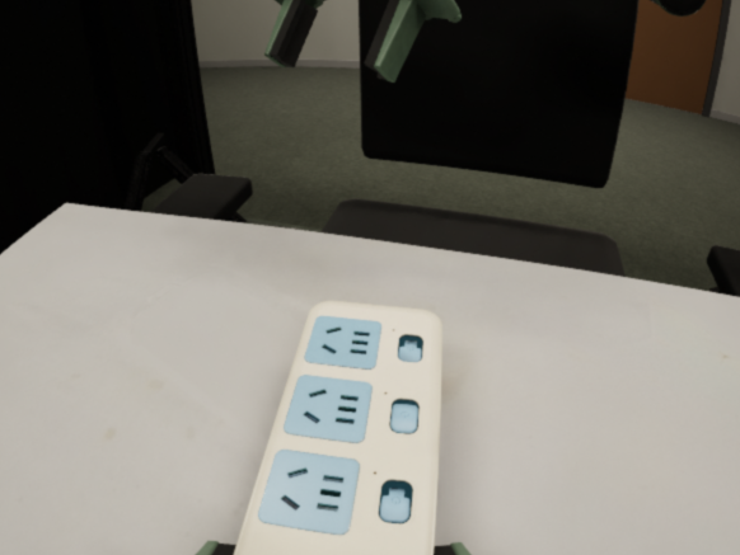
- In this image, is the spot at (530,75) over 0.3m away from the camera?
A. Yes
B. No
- A. Yes
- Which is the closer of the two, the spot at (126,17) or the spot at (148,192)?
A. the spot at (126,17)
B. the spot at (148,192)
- A. the spot at (126,17)
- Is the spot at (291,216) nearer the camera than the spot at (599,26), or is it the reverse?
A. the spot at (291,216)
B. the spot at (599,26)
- B. the spot at (599,26)
